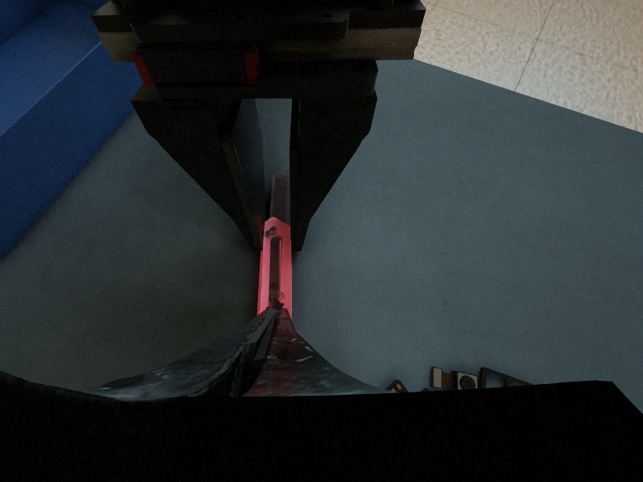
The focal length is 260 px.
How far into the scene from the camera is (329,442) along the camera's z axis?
6.9 centimetres

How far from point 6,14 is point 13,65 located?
0.042 m

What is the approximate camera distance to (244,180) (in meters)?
0.098

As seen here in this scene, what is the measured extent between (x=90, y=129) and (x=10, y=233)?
71 millimetres

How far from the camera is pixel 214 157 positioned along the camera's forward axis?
0.086 meters

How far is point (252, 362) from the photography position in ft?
0.181

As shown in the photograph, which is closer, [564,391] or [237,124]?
[564,391]

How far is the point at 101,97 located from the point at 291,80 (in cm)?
15.1

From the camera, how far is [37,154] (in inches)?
4.80

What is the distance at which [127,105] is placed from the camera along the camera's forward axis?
0.527 ft

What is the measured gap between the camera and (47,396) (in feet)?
0.042

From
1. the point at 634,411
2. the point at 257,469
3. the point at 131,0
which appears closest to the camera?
the point at 634,411

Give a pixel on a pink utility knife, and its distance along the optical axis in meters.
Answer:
[274, 255], 0.133 meters

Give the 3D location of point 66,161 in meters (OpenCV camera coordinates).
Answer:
(-0.147, -0.045, 0.136)

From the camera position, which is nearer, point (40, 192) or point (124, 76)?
point (40, 192)

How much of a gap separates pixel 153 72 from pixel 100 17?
0.015 metres

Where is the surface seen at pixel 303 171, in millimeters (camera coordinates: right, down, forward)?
(-8, -24, 93)

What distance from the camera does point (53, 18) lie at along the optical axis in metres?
0.192
